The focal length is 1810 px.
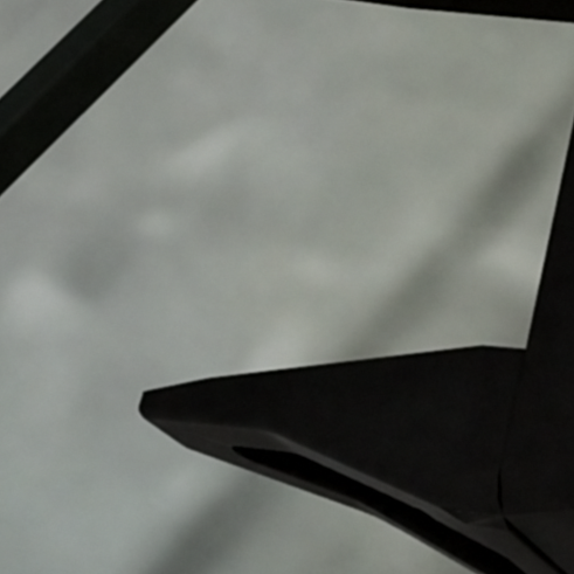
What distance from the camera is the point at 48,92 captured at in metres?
0.699

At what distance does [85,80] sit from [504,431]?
0.531 meters

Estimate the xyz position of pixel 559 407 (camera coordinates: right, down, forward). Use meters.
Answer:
(0.030, 0.013, 0.201)

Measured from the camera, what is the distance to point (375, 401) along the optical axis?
219mm

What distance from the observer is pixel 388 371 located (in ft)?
0.722

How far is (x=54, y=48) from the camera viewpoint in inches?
27.80

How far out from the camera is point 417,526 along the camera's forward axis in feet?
0.836

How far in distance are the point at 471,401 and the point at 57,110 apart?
1.712 ft

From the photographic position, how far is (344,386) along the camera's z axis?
0.741ft

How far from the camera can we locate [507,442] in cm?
20.0

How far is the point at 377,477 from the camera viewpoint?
21.4 centimetres

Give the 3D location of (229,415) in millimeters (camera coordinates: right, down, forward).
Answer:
(-8, 17, 244)

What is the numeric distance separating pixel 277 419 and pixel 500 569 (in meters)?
0.042
